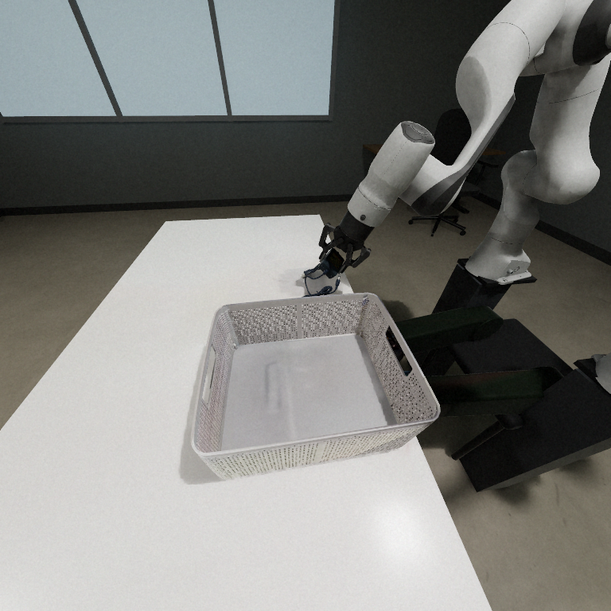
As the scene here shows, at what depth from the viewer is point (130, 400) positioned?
474mm

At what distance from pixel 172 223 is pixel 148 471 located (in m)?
1.058

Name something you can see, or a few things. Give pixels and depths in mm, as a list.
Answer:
- gray container (276,416): 448 mm
- black power cord (333,261): 643 mm

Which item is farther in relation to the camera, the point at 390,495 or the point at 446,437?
the point at 446,437

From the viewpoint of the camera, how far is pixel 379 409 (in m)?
0.459

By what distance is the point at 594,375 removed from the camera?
0.569 meters

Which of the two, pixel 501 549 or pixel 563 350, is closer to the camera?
pixel 501 549

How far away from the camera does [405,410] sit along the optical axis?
0.421 metres

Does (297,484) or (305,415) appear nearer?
(297,484)

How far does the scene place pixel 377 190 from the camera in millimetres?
462

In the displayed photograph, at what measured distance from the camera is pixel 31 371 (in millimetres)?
1380

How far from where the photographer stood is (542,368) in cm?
73.2

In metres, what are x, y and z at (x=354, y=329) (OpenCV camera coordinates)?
(0.125, 0.062, 0.594)

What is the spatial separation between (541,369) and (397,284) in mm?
1346

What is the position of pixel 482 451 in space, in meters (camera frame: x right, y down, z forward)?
(0.696, 0.574, 0.917)

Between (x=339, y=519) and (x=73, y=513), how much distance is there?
0.395 metres

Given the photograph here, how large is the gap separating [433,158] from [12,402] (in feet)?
7.010

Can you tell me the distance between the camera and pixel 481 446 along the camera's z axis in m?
0.919
